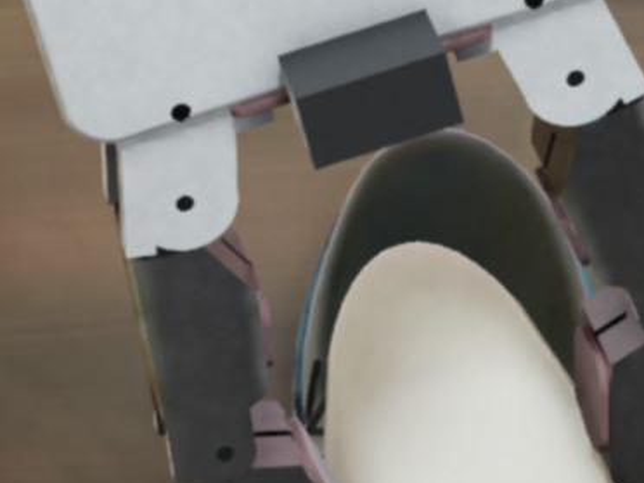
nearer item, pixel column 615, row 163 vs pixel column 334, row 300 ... pixel column 615, row 163
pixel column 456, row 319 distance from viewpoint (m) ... 1.37
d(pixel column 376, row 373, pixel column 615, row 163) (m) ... 0.11
